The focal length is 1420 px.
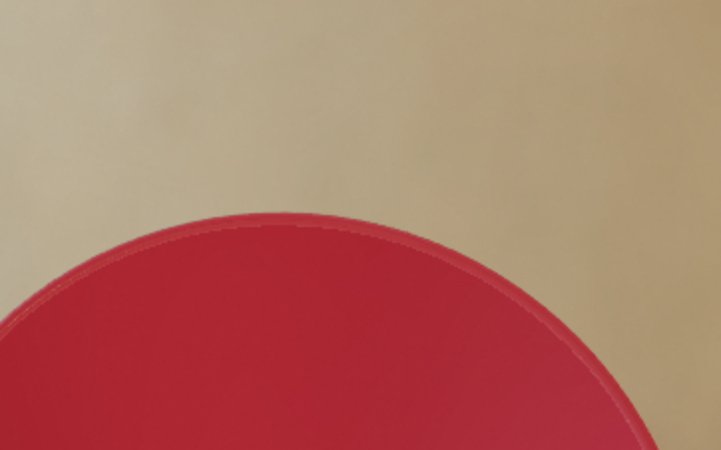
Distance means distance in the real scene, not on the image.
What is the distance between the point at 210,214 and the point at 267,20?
0.04 metres

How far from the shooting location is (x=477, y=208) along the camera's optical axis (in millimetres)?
274

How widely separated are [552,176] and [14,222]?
0.12 metres

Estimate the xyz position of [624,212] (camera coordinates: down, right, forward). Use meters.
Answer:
(-0.002, 0.048, 0.264)

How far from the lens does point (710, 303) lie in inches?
10.03

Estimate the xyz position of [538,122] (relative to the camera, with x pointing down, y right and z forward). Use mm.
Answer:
(-19, 34, 275)

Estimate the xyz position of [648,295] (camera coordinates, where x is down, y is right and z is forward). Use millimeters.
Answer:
(13, 51, 259)

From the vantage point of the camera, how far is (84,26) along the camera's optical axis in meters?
0.32

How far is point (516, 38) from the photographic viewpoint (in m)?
0.28

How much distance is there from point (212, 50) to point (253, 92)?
0.049 ft

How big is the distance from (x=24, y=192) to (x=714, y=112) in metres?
0.15

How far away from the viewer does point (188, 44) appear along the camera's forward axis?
30.7 cm

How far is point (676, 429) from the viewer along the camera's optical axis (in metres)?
0.25

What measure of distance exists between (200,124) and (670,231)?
0.330ft

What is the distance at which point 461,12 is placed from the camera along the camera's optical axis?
28.6 cm

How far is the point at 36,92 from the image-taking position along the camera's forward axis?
0.32 meters

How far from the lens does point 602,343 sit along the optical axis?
10.21 inches

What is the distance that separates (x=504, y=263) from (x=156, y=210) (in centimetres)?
7.7
